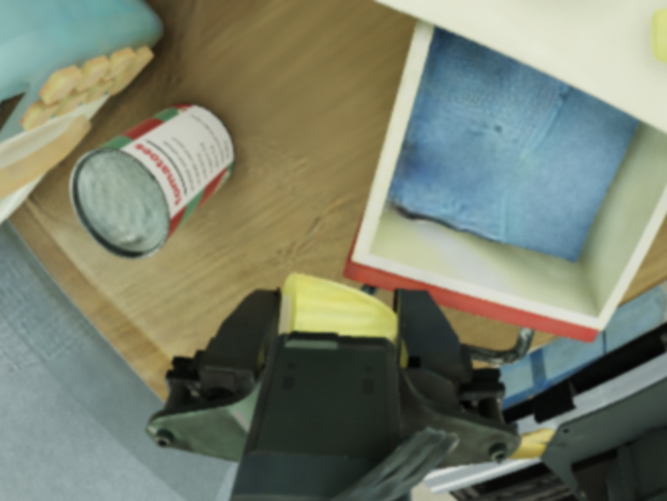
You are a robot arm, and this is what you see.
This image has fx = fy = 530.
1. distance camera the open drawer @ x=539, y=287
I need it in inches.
Around 8.3 inches.
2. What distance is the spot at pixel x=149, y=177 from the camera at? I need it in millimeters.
I'd estimate 221 millimeters.
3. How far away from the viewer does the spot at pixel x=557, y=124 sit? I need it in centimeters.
Estimated at 20.2 centimeters.
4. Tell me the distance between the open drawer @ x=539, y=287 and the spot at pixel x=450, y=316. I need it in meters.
I get 0.111 meters.
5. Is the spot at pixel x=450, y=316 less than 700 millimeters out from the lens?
Yep.
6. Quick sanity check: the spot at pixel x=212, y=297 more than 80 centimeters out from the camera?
Nope.
